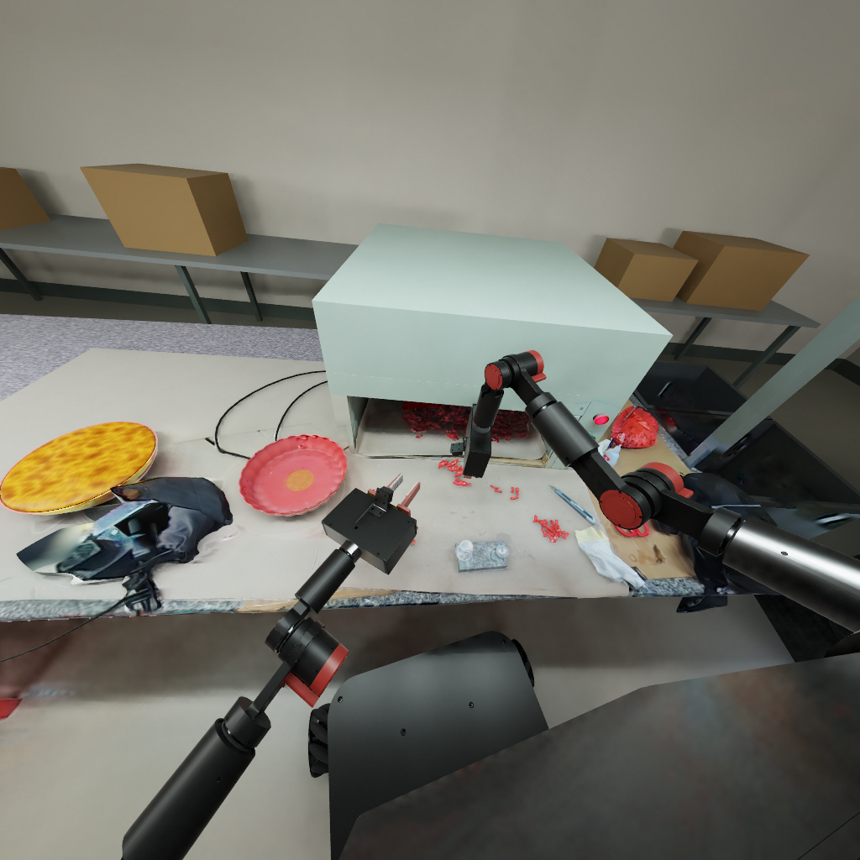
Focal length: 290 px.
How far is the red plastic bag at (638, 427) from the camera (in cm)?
100.0
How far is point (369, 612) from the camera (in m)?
1.198
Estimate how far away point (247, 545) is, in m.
0.644
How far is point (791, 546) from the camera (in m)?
0.307
